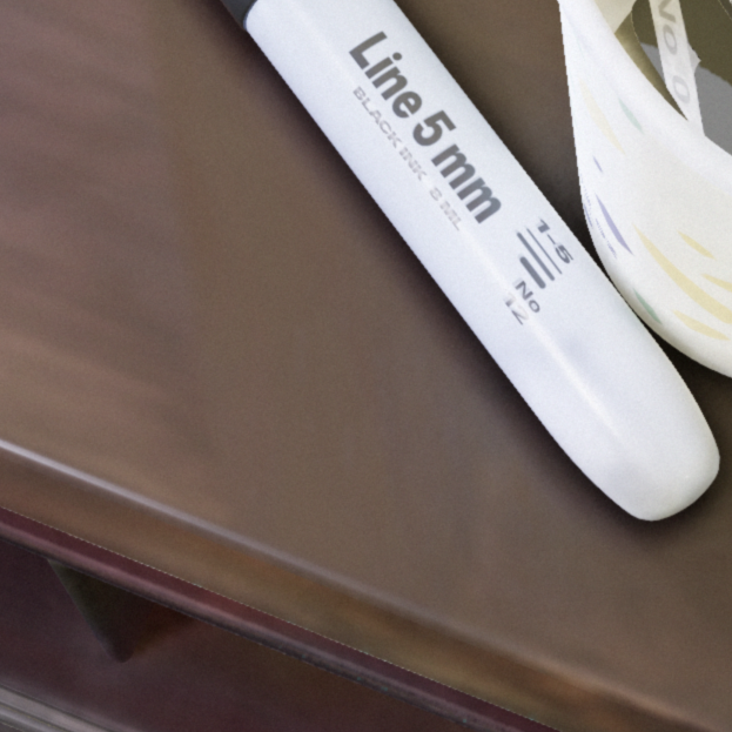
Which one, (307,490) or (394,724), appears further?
(394,724)

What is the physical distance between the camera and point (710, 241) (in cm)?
31.4

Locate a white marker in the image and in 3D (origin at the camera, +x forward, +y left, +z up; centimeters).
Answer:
(498, 253), at (37.1, -1.7, 1.4)

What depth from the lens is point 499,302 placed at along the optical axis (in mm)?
371

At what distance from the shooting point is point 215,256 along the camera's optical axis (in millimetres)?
390

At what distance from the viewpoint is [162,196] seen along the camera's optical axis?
39.2cm

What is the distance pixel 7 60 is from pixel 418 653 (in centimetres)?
9.7

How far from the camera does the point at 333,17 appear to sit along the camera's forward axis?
0.379m

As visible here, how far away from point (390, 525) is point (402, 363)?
22mm

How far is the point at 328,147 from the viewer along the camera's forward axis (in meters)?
0.394

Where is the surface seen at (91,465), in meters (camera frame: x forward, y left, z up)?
(0.383, 0.036, -0.013)

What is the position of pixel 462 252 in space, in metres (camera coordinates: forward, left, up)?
(0.373, -0.012, 0.014)

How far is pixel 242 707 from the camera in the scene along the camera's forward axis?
24.57 inches

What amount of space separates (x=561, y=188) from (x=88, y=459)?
0.072 meters

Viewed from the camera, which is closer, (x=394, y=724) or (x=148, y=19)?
(x=148, y=19)

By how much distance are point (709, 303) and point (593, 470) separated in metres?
0.035

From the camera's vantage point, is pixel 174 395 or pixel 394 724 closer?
pixel 174 395

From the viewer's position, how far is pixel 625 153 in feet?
1.026
